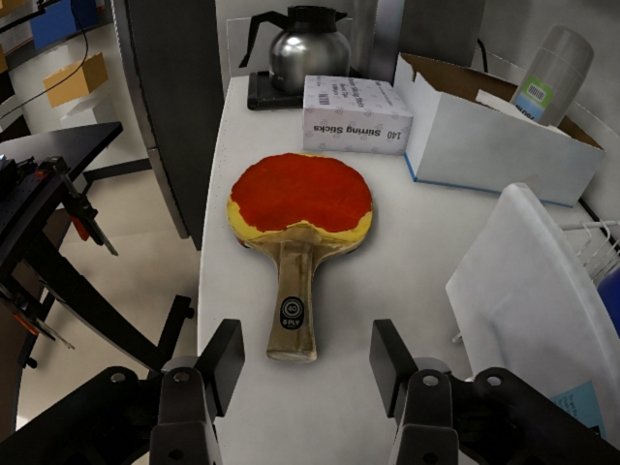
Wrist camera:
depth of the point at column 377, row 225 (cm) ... 28
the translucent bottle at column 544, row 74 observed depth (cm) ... 25
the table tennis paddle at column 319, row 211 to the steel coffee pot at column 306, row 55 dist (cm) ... 33
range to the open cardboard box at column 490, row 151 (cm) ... 27
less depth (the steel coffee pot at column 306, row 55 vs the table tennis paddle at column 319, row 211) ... table tennis paddle
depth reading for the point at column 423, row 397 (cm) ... 6
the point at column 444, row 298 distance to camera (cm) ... 22
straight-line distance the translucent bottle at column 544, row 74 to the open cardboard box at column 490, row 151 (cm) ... 19
